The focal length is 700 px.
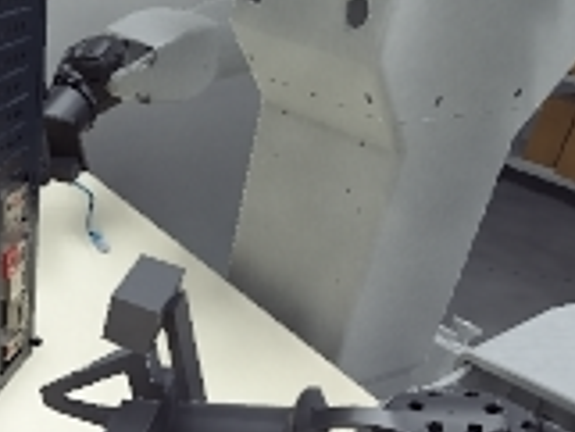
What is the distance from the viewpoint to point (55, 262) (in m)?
0.759

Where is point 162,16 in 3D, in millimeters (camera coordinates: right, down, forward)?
(-156, -238, 864)

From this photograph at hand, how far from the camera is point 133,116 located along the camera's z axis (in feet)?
5.377

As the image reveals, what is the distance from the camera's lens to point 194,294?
29.91 inches

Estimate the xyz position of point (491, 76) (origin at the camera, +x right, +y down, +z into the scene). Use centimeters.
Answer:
(15.6, -11.4, 70.3)

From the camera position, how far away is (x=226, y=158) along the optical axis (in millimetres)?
1907

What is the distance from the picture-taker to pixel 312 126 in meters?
0.737

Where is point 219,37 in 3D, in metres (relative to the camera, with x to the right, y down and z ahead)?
(-0.092, -0.214, 0.895)

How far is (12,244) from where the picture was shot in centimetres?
51.0

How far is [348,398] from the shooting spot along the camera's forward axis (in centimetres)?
65.2

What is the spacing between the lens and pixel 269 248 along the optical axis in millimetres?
802

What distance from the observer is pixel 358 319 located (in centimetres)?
74.2
